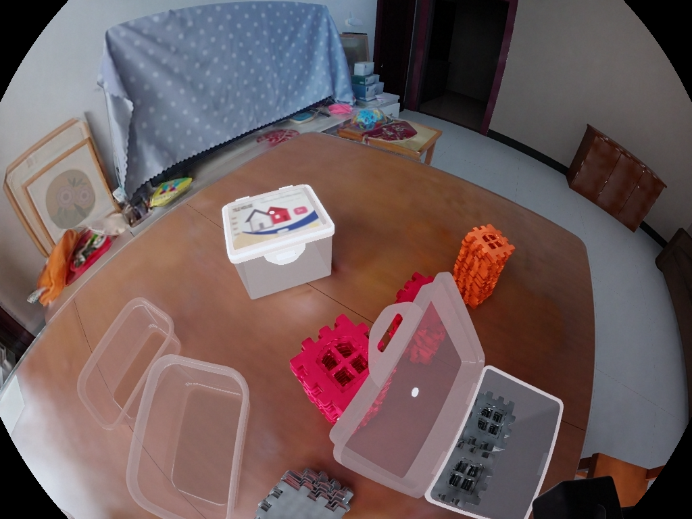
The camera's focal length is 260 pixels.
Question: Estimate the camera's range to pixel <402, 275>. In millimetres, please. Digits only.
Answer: 360

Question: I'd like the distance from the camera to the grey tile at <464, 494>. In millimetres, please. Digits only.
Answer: 134

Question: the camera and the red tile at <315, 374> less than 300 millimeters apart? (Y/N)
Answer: Y

